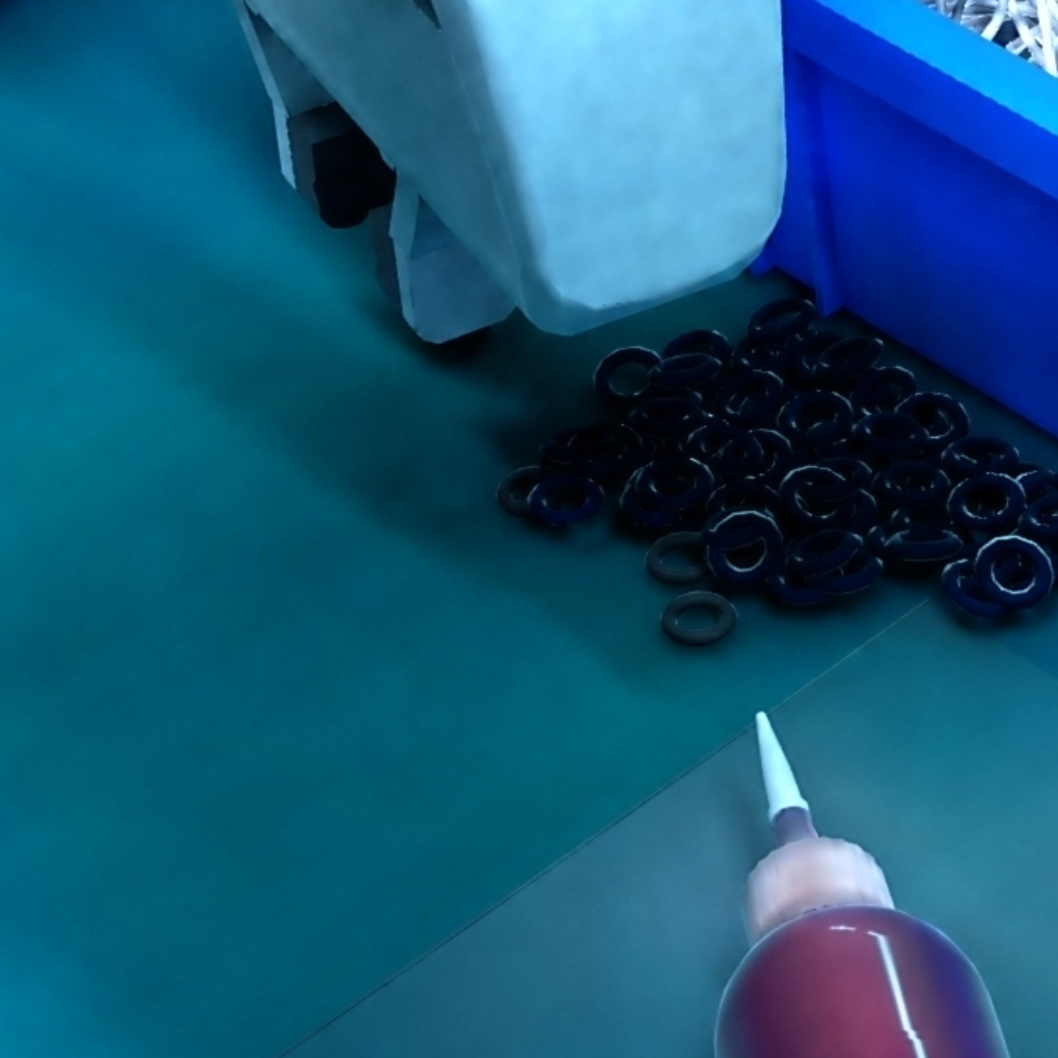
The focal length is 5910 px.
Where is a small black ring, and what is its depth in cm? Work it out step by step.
Pixel: (668, 628)
Opposite edges: (660, 619), (737, 619)
Size in the image = 737 − 660 = 77 px
Real size ≈ 1.1 cm
Distance from the camera = focal length × real size / size in the image = 5910 × 1.1 / 77 = 84.4 cm
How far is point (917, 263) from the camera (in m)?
0.901
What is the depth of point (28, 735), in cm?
86.5
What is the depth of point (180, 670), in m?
0.874
